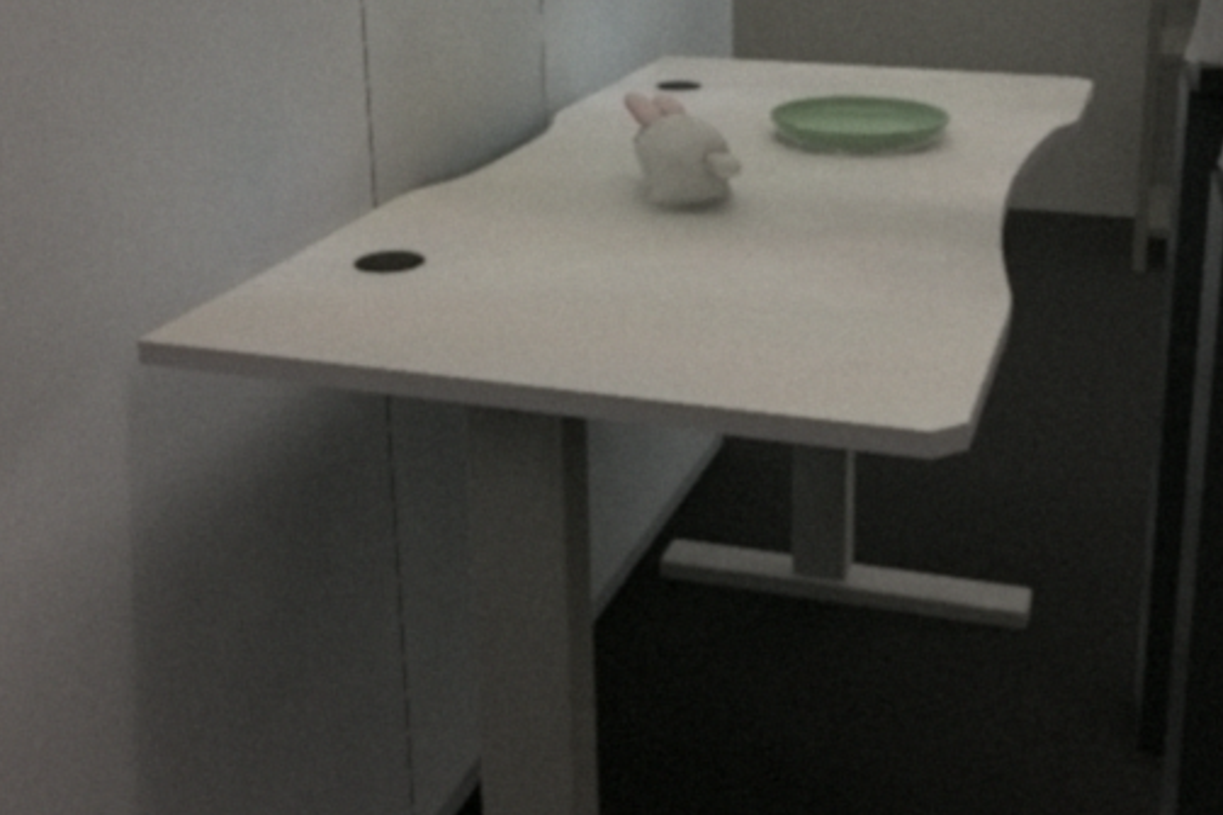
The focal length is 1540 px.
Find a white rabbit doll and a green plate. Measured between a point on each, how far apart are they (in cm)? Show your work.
White rabbit doll: pixel (677, 149), depth ≈ 143.0 cm
Green plate: pixel (810, 117), depth ≈ 180.6 cm
Gap in the image plane ≈ 14.5 cm
Depth gap = 180.6 − 143.0 = 37.6 cm
Total distance = √(gap in the image plane² + depth gap²) = √(14.5² + 37.6²) = 40.3 cm
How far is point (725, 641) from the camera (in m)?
2.13
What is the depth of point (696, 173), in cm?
142.9
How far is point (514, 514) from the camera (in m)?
1.15
